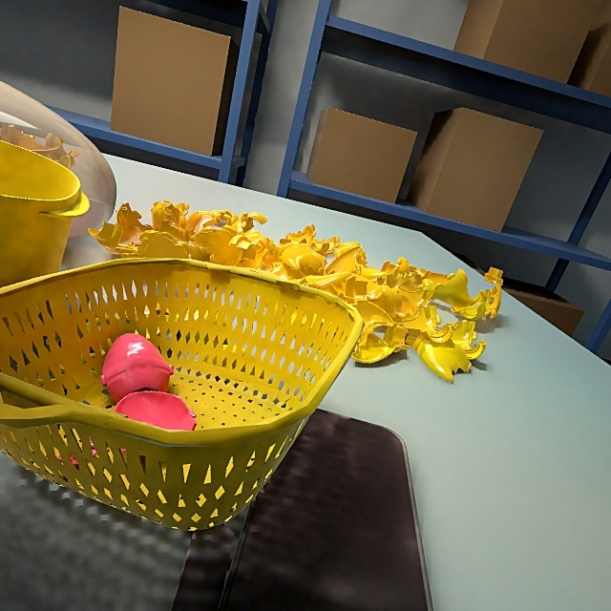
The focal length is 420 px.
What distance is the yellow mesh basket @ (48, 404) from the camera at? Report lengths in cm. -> 13.0
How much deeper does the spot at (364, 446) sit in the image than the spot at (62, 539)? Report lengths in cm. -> 8.3
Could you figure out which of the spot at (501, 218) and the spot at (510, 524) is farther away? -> spot at (501, 218)
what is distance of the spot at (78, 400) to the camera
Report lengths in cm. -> 23.6
